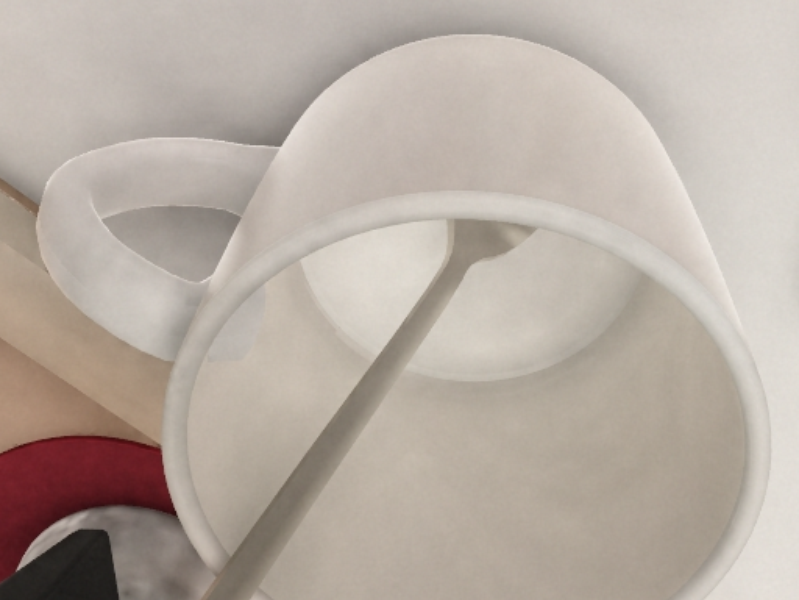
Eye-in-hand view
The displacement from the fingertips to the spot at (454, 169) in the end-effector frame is 0 cm to the left, 2 cm up and 6 cm forward.
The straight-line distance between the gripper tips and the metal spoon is 8 cm.
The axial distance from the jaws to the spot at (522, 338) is 13 cm.
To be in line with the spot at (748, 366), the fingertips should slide 4 cm to the right.
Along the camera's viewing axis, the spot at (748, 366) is 16 cm out.
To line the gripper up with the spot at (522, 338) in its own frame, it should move 1 cm to the right and 5 cm down.
